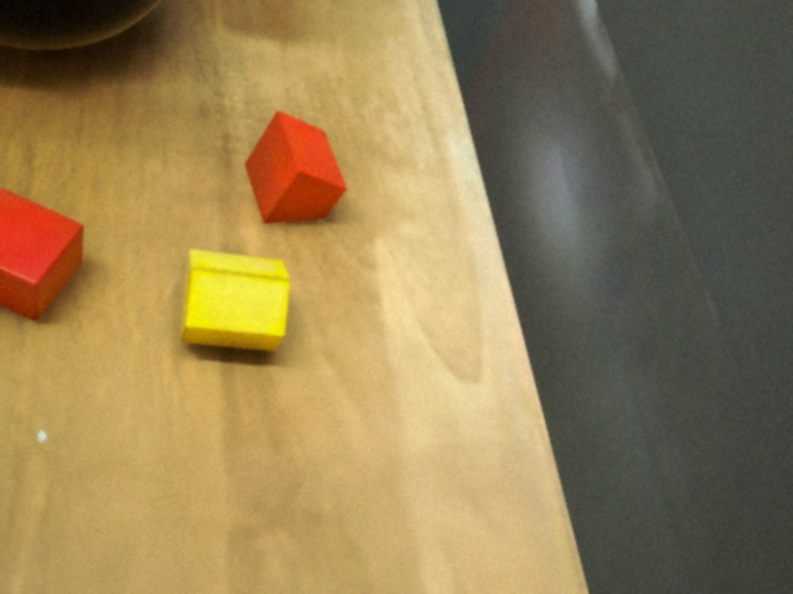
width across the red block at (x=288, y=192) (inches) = 1.7
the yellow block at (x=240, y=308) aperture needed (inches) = 1.7
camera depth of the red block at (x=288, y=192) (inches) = 16.2
